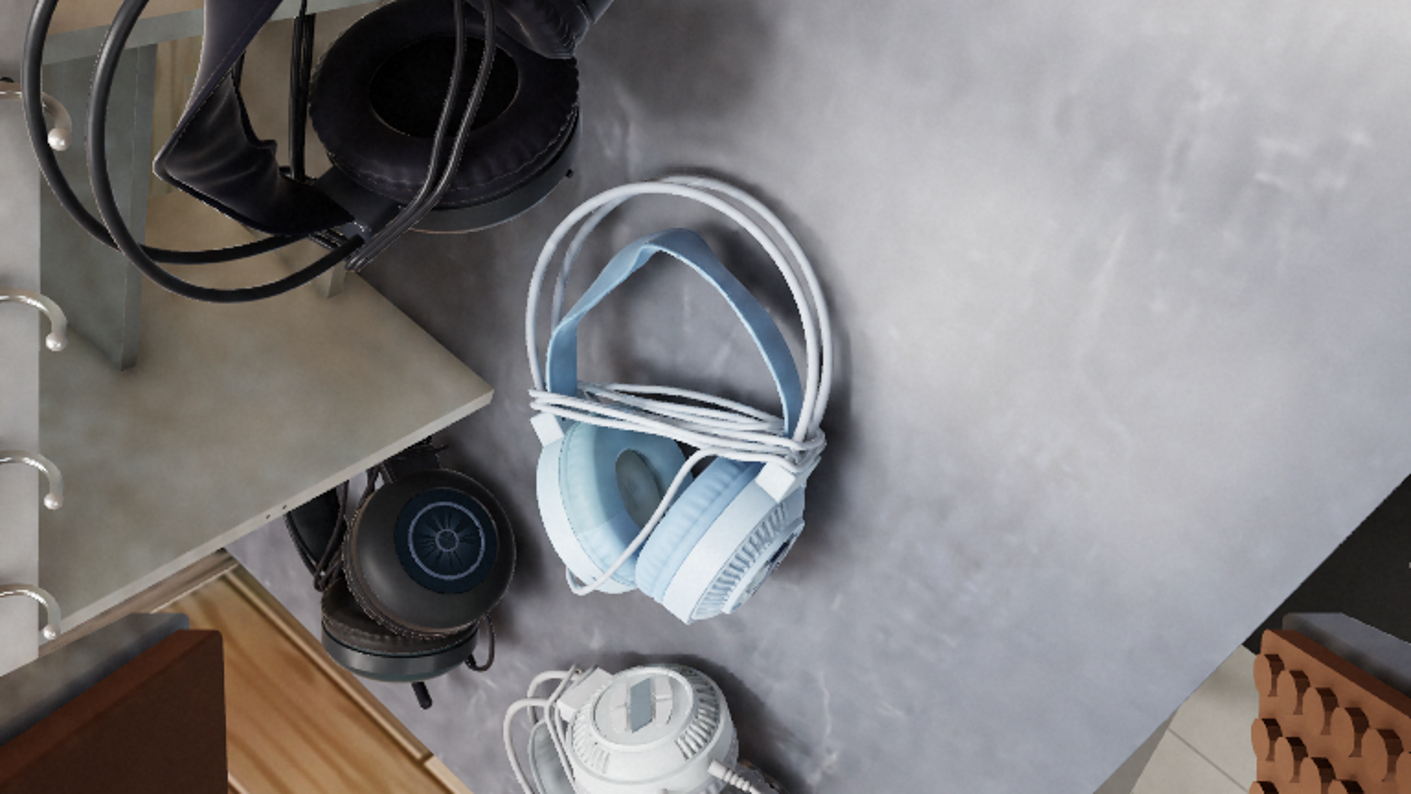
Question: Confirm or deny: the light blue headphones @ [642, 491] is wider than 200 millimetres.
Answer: no

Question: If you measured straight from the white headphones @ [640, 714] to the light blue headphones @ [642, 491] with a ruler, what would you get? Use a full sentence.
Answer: Between the white headphones @ [640, 714] and the light blue headphones @ [642, 491], the distance is 139 millimetres.

